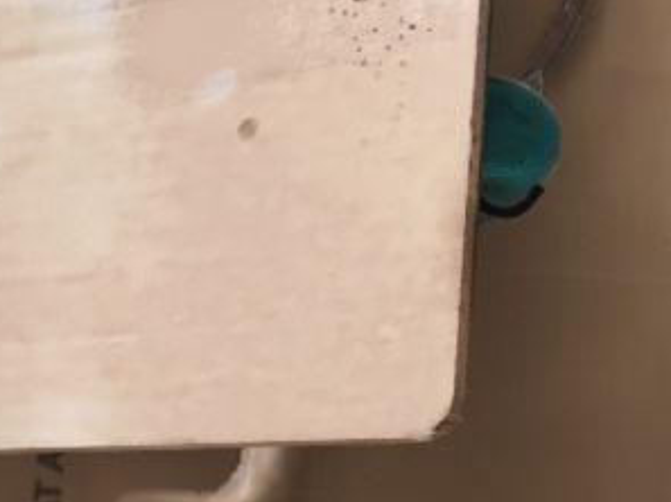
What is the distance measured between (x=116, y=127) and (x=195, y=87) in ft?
0.122

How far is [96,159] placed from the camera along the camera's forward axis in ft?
3.178

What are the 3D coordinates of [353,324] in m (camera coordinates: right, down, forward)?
(0.006, 0.025, 0.882)

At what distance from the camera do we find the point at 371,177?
2.930ft

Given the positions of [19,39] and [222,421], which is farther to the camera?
[19,39]

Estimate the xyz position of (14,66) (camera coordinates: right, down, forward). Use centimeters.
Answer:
(-12.2, -7.0, 100.5)

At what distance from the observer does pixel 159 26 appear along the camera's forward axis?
96.7 centimetres

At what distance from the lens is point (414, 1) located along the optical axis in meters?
0.902

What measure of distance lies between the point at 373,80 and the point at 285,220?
57 millimetres

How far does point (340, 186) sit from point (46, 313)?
132 mm

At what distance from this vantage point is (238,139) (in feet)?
3.057

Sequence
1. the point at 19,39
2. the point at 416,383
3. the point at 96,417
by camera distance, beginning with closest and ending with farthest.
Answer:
the point at 416,383, the point at 96,417, the point at 19,39

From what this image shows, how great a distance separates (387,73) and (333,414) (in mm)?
119

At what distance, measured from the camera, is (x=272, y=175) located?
0.919 metres

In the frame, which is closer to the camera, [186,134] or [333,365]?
[333,365]

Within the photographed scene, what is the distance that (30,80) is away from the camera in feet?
3.277

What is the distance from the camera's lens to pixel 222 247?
36.35 inches
